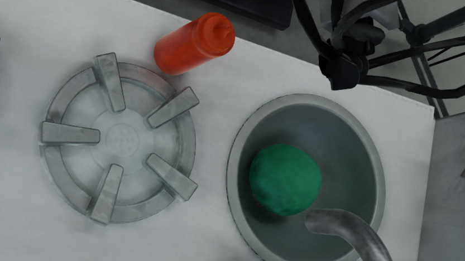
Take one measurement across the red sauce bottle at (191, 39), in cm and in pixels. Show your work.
Actual size ≈ 3.5 cm
Edge pixels: (184, 25), (203, 64)
Size in pixels = √((203 − 184)² + (64 − 25)²) = 43 px
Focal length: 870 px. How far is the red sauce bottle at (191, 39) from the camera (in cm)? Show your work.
Depth = focal length × actual size / size in pixels = 870 × 3.5 / 43 = 70.8 cm
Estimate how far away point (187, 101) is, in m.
0.72
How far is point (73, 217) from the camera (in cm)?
69.4
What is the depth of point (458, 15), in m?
1.25
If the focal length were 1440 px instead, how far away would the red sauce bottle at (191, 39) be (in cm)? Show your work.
Depth = focal length × actual size / size in pixels = 1440 × 3.5 / 43 = 117.2 cm
